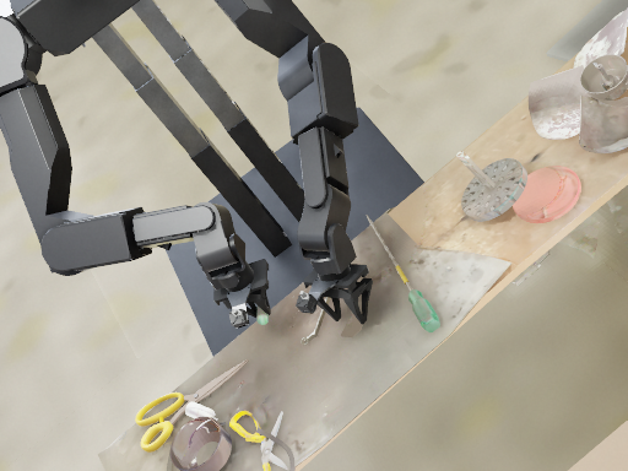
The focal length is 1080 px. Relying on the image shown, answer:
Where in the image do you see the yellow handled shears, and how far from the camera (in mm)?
(155,445), 1975 mm

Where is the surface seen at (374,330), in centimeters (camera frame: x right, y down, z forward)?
(10.7, 16.7, 190.6)

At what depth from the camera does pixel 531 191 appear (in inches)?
75.83

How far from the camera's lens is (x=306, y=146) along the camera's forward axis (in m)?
1.88

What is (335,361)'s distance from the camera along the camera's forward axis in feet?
6.26

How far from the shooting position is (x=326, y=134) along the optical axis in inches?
74.09

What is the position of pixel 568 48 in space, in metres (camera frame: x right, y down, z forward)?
(0.657, -0.483, 2.797)

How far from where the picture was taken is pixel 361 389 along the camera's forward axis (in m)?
1.83

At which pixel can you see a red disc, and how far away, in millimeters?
(558, 193), 1893 millimeters

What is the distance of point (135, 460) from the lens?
6.555 feet

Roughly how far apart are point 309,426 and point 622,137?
2.419 ft

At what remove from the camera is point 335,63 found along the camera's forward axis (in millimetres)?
1932

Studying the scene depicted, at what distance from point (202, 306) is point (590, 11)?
1280mm

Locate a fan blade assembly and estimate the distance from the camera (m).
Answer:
(597,77), 1.982 m

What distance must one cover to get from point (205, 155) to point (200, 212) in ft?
1.52

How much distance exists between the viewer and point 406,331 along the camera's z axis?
1868 mm

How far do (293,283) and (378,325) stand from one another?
52.6 cm

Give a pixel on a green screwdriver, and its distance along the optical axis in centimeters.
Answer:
(426, 308), 184.1 centimeters

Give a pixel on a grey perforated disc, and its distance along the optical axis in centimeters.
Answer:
(491, 201), 191.8 centimeters

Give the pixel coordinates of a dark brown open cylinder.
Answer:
(187, 455)

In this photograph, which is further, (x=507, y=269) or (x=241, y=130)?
(x=241, y=130)

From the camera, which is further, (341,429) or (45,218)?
(45,218)

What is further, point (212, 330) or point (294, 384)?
point (212, 330)
